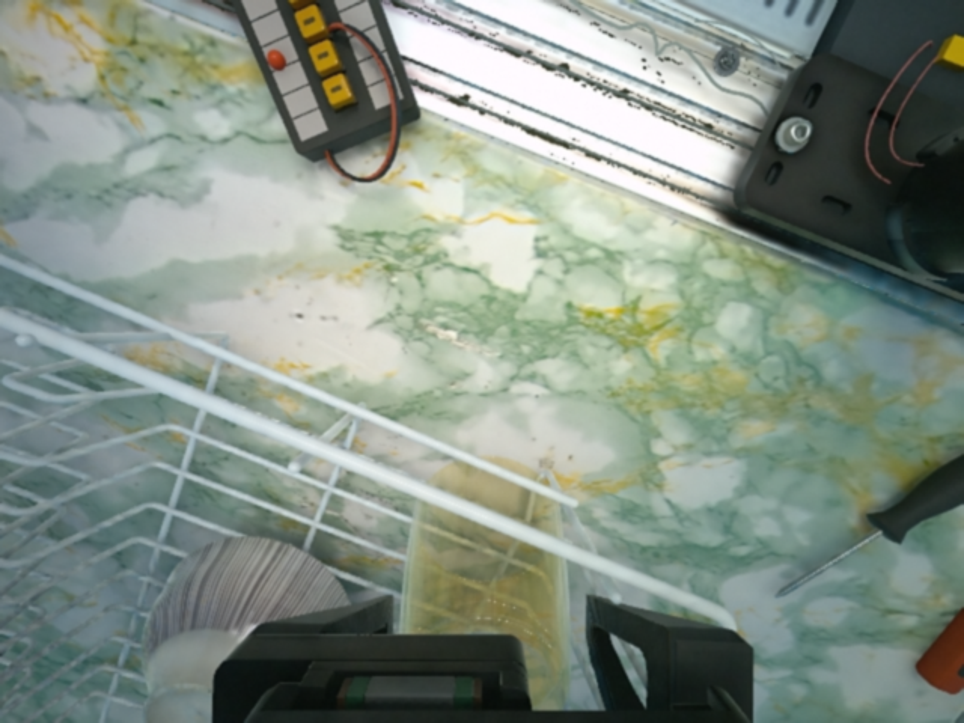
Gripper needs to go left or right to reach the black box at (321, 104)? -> left
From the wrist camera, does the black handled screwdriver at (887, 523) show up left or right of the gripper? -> right
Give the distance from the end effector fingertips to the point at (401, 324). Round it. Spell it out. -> fifteen centimetres
